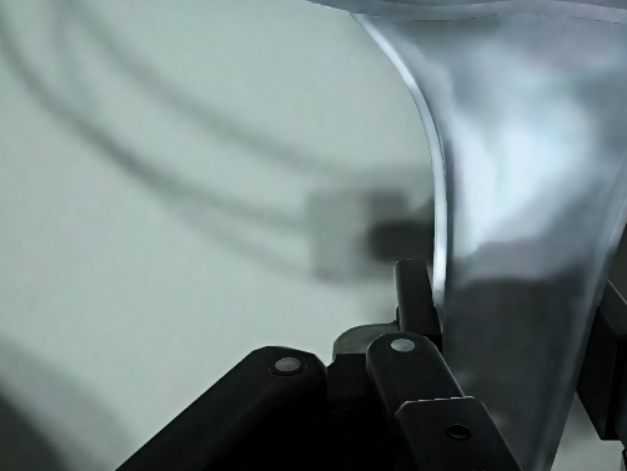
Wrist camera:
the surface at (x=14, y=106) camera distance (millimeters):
183
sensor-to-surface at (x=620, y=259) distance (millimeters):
202
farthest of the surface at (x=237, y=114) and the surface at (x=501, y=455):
surface at (x=237, y=114)
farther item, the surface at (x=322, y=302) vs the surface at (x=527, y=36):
surface at (x=322, y=302)
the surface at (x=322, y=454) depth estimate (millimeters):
116
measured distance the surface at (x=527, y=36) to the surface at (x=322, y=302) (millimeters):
114
